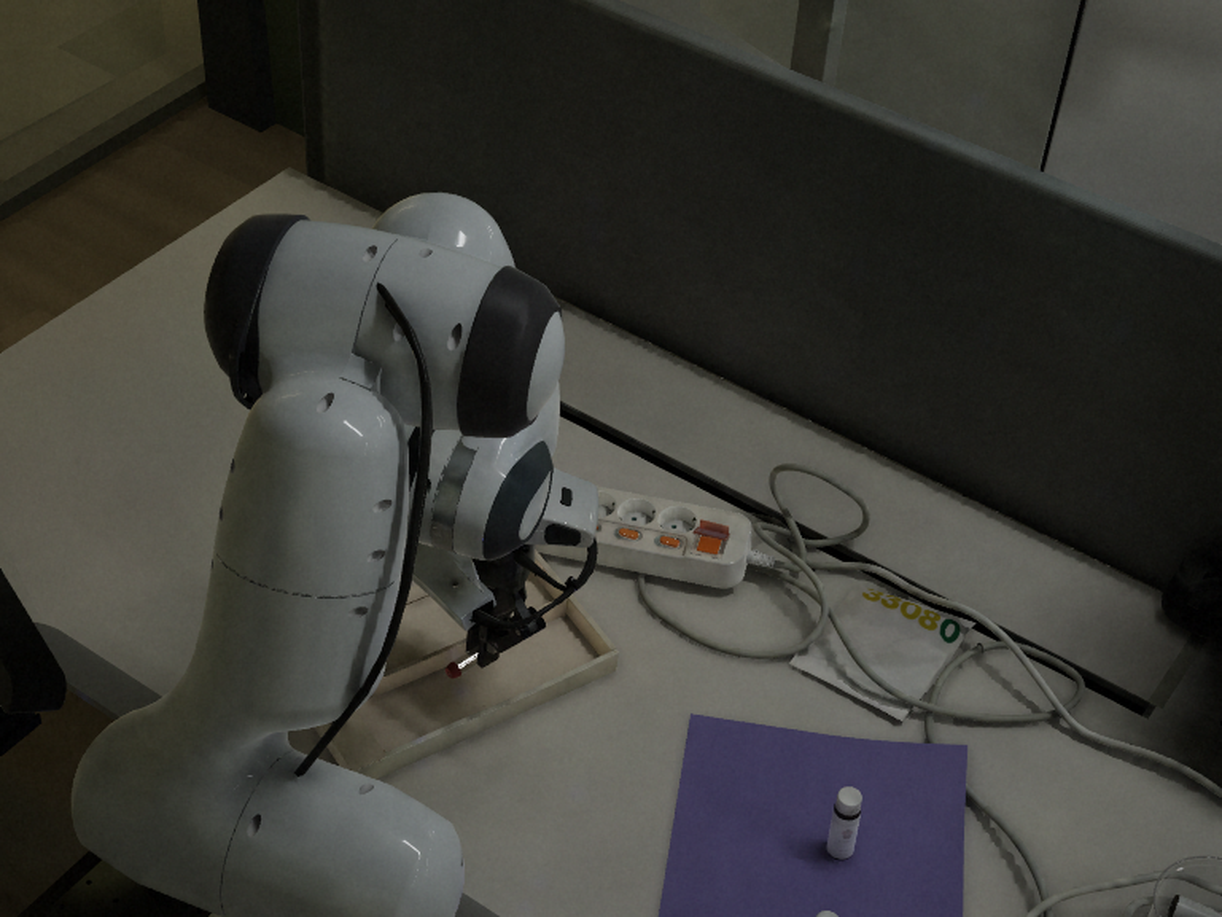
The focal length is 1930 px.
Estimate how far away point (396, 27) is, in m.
2.181
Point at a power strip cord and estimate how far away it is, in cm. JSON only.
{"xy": [825, 610], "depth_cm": 186.1}
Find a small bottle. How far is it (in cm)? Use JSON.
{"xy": [842, 831], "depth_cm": 166.3}
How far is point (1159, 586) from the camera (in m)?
1.968
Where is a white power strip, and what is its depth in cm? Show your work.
Location: (697, 554)
Endpoints: (675, 579), (689, 503)
Apparent size = sqrt((689 - 675)^2 + (579 - 503)^2) = 77 px
True size ≈ 8.2 cm
Distance = focal length * true size / apparent size = 1930 * 8.2 / 77 = 205.5 cm
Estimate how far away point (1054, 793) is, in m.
1.764
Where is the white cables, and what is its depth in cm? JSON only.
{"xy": [1165, 760], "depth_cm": 177.9}
